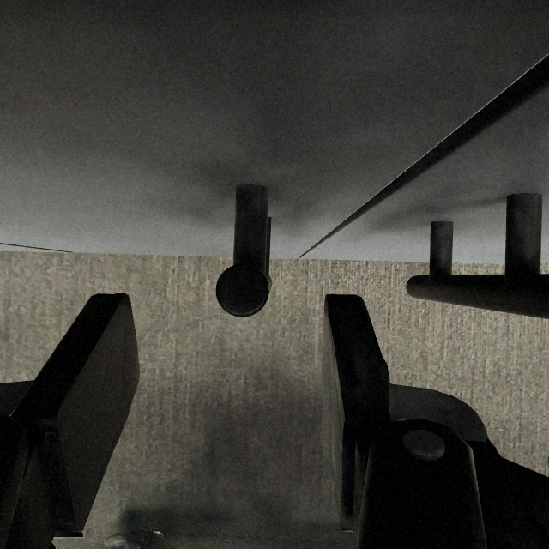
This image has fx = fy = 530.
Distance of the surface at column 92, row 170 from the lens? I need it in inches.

5 in

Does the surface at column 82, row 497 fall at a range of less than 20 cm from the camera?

Yes

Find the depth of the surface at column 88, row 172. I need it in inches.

6 in

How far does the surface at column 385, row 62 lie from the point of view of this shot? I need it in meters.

0.06 m

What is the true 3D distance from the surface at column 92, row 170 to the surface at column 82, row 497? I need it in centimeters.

9 cm

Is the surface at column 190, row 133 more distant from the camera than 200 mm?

No

